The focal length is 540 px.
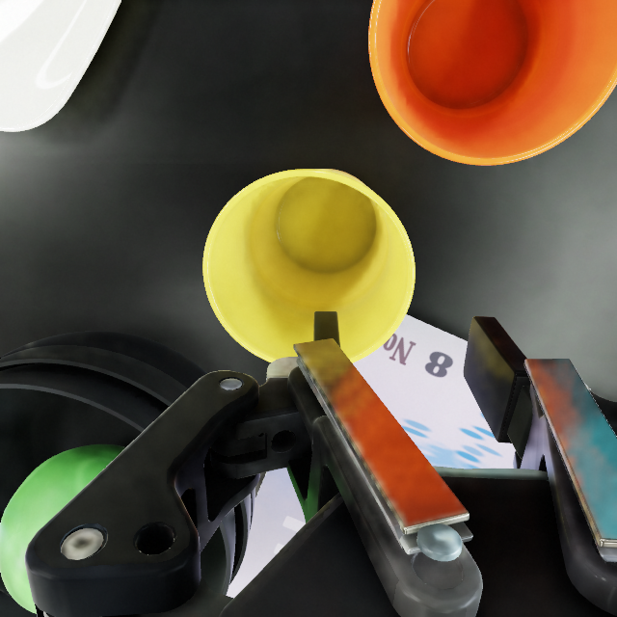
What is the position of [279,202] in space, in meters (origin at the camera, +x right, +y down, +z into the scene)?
(-0.015, -0.052, 0.267)

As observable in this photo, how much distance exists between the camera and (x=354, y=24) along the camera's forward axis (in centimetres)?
23.9

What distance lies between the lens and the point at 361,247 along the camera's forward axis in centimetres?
27.3

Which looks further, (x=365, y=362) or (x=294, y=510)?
(x=294, y=510)

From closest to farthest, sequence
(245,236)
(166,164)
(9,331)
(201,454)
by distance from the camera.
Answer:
1. (201,454)
2. (245,236)
3. (166,164)
4. (9,331)

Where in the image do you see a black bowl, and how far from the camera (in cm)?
[180,364], 26.6 cm

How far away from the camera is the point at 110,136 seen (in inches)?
10.67

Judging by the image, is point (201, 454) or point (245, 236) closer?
point (201, 454)

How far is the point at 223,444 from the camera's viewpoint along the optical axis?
0.118 meters

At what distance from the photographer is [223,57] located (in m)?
0.251

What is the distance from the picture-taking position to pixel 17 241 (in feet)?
0.983

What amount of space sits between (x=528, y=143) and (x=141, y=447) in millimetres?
154

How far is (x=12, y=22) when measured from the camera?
0.250 metres

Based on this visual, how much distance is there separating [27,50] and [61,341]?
0.136 m

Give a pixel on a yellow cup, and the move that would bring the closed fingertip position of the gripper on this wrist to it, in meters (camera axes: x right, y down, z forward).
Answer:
[329, 255], offset (-0.019, -0.037, 0.105)

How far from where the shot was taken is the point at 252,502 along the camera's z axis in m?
0.272

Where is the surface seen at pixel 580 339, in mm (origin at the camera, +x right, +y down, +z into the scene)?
(142, 16, 282)

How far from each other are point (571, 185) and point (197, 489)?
0.229 metres

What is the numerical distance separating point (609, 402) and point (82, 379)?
0.200m
